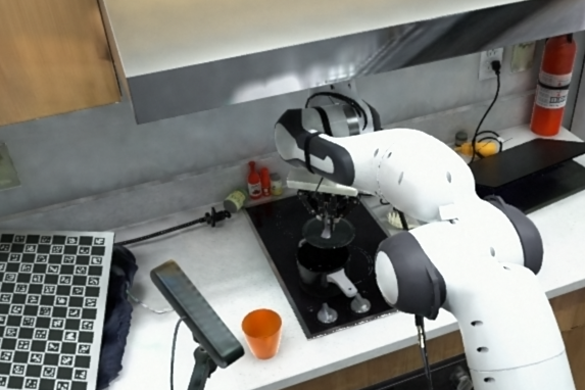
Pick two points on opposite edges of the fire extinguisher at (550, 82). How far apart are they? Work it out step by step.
Actual span ≈ 8.5 cm
Edges: (537, 80), (568, 87)
Apparent span = √((568 − 537)² + (87 − 80)²) = 32 px
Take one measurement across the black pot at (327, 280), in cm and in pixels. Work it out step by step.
Actual span ≈ 11.0 cm
Edges: (298, 272), (349, 264)
Apparent span = √((349 − 298)² + (272 − 264)²) = 52 px
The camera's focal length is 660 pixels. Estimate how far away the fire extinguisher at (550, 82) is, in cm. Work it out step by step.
Depth = focal length × actual span / apparent span = 660 × 8.5 / 32 = 175.3 cm
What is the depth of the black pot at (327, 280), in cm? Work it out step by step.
Depth = focal length × actual span / apparent span = 660 × 11.0 / 52 = 139.6 cm
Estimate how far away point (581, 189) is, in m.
1.680
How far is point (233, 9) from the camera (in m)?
0.924
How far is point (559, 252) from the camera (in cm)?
151.1
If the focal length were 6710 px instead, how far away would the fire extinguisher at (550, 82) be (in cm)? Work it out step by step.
Depth = focal length × actual span / apparent span = 6710 × 8.5 / 32 = 1782.3 cm
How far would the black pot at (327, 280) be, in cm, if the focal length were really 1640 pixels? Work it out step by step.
Depth = focal length × actual span / apparent span = 1640 × 11.0 / 52 = 346.9 cm
